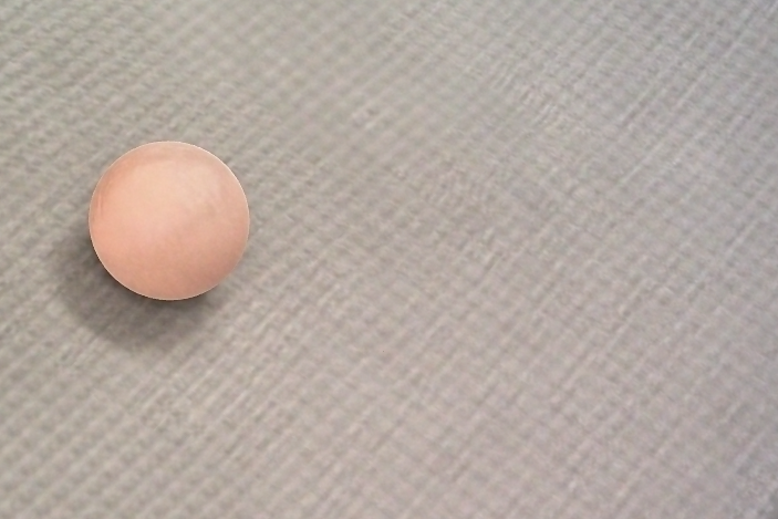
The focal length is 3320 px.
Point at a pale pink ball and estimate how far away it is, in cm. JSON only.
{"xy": [173, 215], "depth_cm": 125.5}
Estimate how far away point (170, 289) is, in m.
1.269
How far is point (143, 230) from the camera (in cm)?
125.7
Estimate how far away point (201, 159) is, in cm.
127.1
